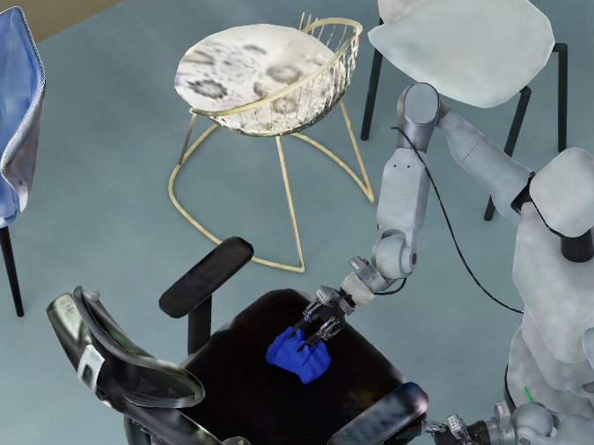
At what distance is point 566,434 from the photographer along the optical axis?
432.0 centimetres

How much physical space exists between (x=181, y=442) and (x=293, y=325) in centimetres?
84.7

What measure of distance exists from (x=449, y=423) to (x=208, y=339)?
2.150 feet

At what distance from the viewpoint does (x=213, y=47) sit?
526.0 cm

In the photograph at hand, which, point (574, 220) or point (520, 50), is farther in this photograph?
point (520, 50)

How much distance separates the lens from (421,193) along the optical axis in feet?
14.65

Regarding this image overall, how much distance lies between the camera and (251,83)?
202.42 inches

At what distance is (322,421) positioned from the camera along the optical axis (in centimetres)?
443.4

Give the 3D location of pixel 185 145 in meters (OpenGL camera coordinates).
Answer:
(-0.312, 0.215, -5.522)

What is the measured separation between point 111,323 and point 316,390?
0.76m

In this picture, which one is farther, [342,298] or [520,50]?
[520,50]

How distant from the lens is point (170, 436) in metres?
3.82

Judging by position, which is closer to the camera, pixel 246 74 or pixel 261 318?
pixel 261 318

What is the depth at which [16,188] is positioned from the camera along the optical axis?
4.83 metres

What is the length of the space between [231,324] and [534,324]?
70.9 centimetres

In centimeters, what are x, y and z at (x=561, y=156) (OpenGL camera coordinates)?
(55.5, 13.7, -415.8)

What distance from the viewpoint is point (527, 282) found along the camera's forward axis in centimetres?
443.7
